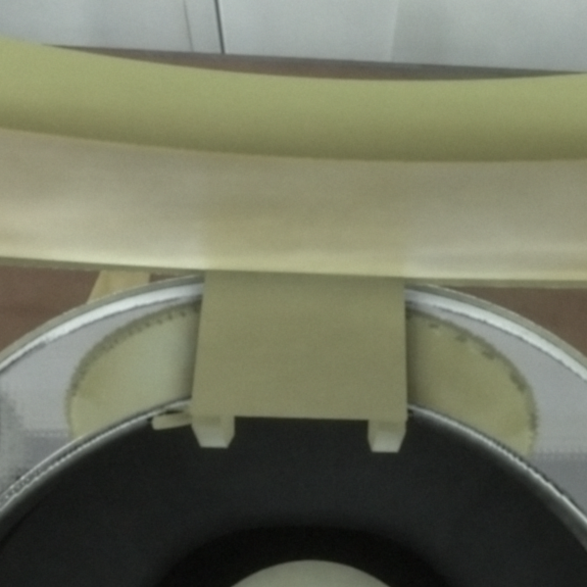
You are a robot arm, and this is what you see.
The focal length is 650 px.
Need the closer of the spot at pixel column 569, row 400 and the spot at pixel column 275, row 429 to the camera.
=> spot at pixel column 569, row 400
Need the closer of the spot at pixel column 483, row 405 and the spot at pixel column 314, row 463 to the camera.
=> spot at pixel column 483, row 405
Need the closer of the spot at pixel column 91, row 310 and the spot at pixel column 481, row 17 to the camera.
=> spot at pixel column 91, row 310
Along the viewing direction, how far away is the spot at pixel column 460, row 363 (centimeters)? Roughly is fine.
=> 9
If you measured straight from the spot at pixel column 314, row 463 to the spot at pixel column 483, row 405 with a ruler, what would you get (centimeters)? Roughly is fine.
=> 8
Find the distance between the spot at pixel column 481, row 17 and the spot at pixel column 460, row 363. Give it in centimeters. Roughly is fine.
=> 40
